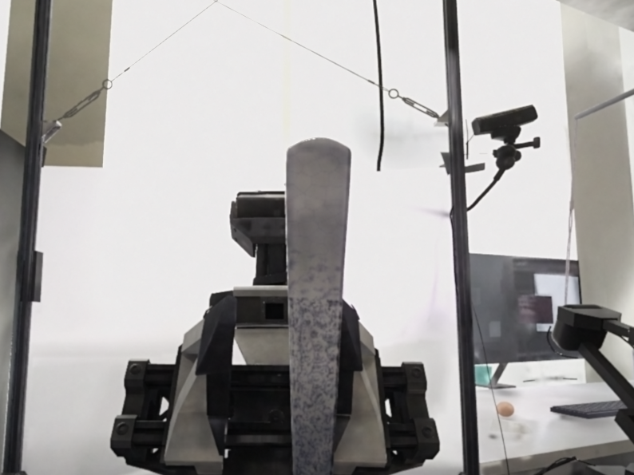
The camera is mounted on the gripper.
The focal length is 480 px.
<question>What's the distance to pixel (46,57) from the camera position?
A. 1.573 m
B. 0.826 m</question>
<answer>B</answer>
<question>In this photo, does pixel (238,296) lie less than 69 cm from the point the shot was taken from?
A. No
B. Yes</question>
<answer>B</answer>
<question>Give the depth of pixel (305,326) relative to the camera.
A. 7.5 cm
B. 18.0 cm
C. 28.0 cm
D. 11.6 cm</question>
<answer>D</answer>
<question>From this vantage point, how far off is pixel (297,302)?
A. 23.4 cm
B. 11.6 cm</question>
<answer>B</answer>
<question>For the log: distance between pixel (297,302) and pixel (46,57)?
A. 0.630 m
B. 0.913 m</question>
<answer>B</answer>
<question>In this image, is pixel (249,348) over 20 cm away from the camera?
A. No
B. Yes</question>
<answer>B</answer>
